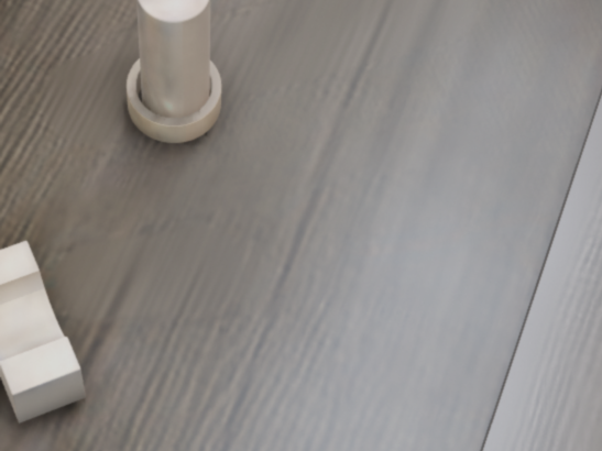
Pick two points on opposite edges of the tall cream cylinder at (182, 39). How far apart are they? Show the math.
Actual size ≈ 2.9 cm
Edges: (138, 39), (209, 39)
Size in the image = 209 − 138 = 71 px
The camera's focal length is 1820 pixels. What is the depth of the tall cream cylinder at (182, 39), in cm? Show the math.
Distance = focal length × actual size ÷ size in the image = 1820 × 2.9 ÷ 71 = 74.3 cm
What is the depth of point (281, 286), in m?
0.764
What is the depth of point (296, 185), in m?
0.787
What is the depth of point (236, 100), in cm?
80.5
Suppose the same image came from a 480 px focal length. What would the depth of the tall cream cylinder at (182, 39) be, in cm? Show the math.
Distance = focal length × actual size ÷ size in the image = 480 × 2.9 ÷ 71 = 19.6 cm
